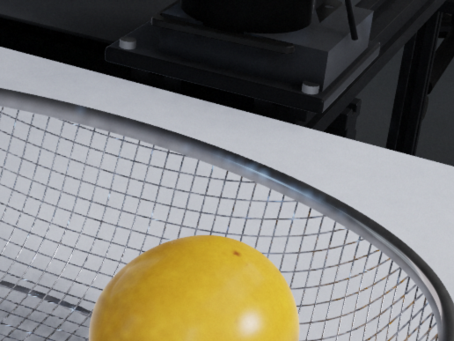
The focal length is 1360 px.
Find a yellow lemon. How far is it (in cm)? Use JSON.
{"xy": [179, 315], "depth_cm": 39.5}
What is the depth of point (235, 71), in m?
0.716
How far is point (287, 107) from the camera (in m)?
0.716
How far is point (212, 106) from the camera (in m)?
0.711
